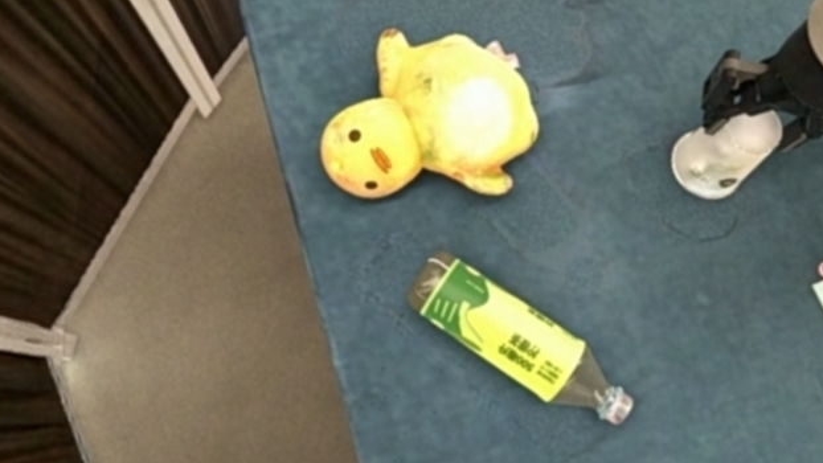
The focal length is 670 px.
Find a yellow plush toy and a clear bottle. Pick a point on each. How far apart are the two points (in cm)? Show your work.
Yellow plush toy: pixel (476, 125), depth ≈ 58.0 cm
Clear bottle: pixel (572, 382), depth ≈ 56.9 cm
Gap across the image ≈ 23.5 cm
Depth gap = 58.0 - 56.9 = 1.1 cm
Straight-line distance = √(gap across the image² + depth gap²) = √(23.5² + 1.1²) = 23.5 cm
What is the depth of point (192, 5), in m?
1.197
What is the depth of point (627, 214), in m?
0.676
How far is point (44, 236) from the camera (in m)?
1.089
